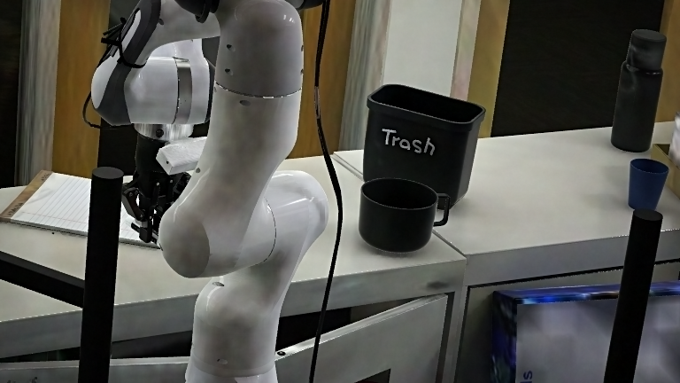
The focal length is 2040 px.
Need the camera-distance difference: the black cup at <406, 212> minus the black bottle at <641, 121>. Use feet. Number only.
-1.9
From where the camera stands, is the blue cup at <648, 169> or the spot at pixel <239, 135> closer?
spot at pixel <239, 135>
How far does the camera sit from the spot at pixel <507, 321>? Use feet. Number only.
10.9
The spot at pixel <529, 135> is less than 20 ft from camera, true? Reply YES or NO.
YES.
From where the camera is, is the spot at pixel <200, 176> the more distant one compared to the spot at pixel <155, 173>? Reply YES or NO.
NO.
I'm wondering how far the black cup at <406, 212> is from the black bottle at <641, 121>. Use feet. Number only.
2.5
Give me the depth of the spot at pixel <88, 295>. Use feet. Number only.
7.1
